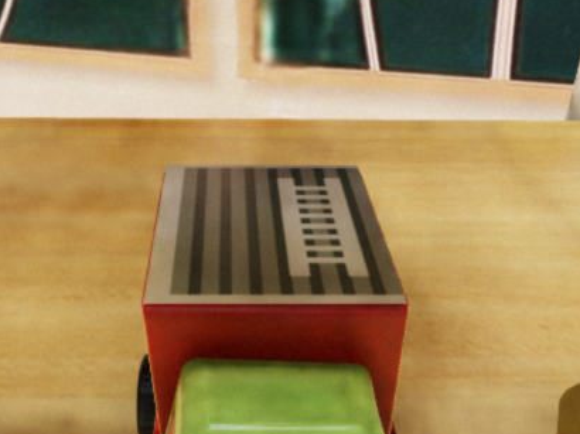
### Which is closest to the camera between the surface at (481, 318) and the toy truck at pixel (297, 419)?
The toy truck at pixel (297, 419) is nearer.

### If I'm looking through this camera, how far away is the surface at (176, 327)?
I'd say 6.1cm.

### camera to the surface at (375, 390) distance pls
6.8cm or so.

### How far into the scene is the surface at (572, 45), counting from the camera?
Estimated at 36.6cm.

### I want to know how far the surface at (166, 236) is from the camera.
I'd estimate 6.9cm.

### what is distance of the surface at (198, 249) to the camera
The camera is 6.8cm from the surface at (198, 249).

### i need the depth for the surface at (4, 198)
Maybe 14.5cm.

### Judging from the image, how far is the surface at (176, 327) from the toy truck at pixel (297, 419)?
That's roughly 1.4cm.

